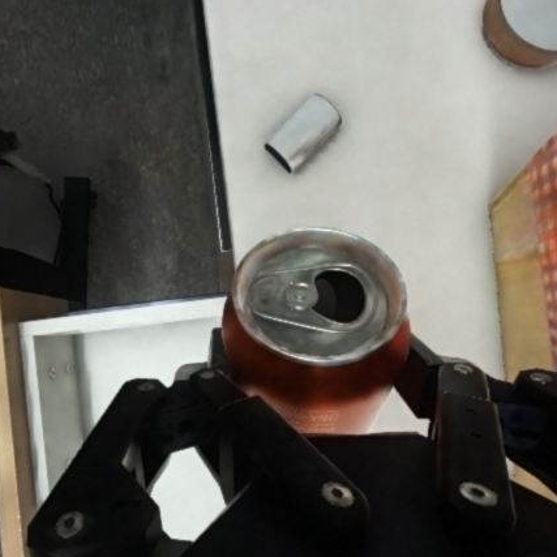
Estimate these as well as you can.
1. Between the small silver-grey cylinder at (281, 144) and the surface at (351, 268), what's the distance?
17.6 cm
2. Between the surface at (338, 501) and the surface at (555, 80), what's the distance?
37.6 cm
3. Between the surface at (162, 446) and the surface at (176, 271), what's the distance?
106.1 cm
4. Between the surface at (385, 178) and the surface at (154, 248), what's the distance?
93.3 cm
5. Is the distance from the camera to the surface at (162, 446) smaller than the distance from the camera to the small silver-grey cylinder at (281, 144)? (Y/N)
Y
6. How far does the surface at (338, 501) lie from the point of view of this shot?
7.0 cm
